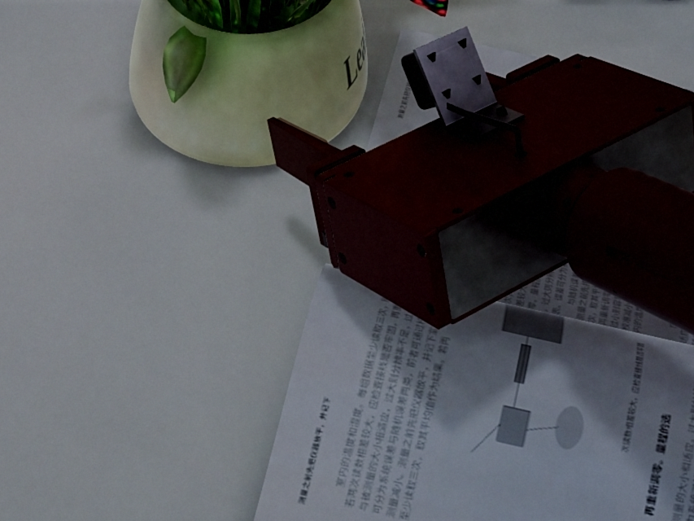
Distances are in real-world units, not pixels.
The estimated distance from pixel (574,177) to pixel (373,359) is 12.0 centimeters.
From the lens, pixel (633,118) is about 67.6 centimeters away.
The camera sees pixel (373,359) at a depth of 70.6 centimeters.
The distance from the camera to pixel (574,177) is 64.8 centimeters.
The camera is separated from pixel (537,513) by 68.8 centimeters.
